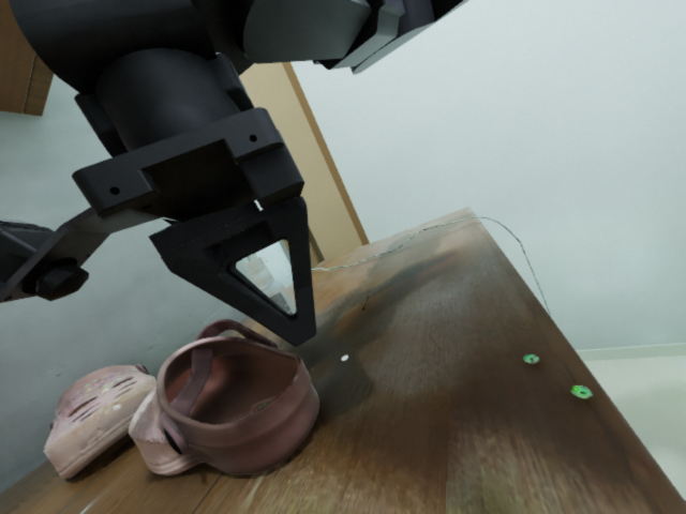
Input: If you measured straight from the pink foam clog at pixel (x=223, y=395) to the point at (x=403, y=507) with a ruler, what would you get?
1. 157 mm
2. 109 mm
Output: 1. 157 mm
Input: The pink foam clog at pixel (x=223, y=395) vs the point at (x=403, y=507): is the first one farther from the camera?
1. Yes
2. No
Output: 1. Yes
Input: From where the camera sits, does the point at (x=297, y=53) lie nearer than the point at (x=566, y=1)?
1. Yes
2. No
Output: 1. Yes
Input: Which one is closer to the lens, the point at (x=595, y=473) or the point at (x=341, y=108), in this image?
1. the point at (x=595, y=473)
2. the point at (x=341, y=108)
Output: 1. the point at (x=595, y=473)
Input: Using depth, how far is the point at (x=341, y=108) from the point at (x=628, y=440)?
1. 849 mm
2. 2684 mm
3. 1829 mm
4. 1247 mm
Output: 4. 1247 mm
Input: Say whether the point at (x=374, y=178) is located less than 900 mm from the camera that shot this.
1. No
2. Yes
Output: 1. No
